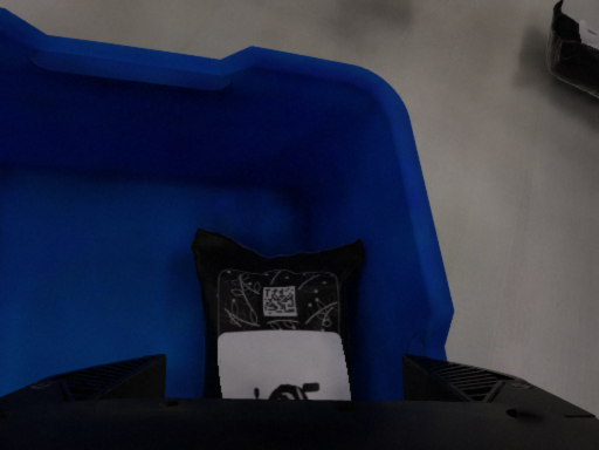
distance camera to pixel (426, 72) ... 33.2 centimeters
pixel (110, 334) camera range ... 19.8 centimeters
the black packet @ (274, 314) observed depth ... 18.4 centimeters
farther from lens, pixel (187, 190) or pixel (15, 394) ... Pixel (187, 190)
pixel (316, 247) distance to camera ... 23.8 centimeters
depth reading for pixel (573, 263) ... 30.3 centimeters
depth to pixel (257, 147) ... 22.0 centimeters
straight-line distance the black packet @ (274, 314) to pixel (15, 394) ... 9.7 centimeters
